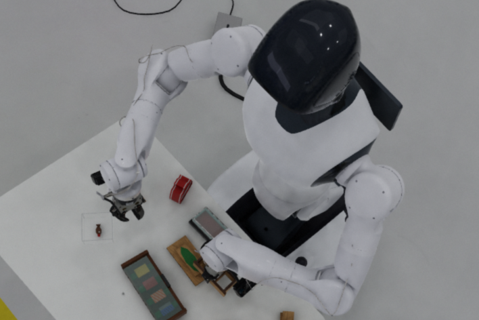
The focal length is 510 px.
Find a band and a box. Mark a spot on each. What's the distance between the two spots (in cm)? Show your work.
Band: at (178, 195), depth ≈ 165.9 cm
Box: at (162, 304), depth ≈ 154.7 cm
Difference in the image plane ≈ 33.4 cm
Depth difference = 165.9 - 154.7 = 11.2 cm
Distance = sqrt(difference in the image plane^2 + depth difference^2) = sqrt(33.4^2 + 11.2^2) = 35.2 cm
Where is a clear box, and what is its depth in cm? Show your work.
Pixel: (107, 235)
Opposite edges: (81, 228), (113, 227)
Size in the image = sqrt((113 - 81)^2 + (228 - 227)^2) = 32 px
Actual size ≈ 9.4 cm
Depth = focal length * actual size / size in the image = 510 * 9.4 / 32 = 149.8 cm
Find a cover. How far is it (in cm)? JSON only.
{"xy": [210, 222], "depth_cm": 165.2}
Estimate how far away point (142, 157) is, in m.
1.303
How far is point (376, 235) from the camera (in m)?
1.216
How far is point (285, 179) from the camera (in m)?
1.234
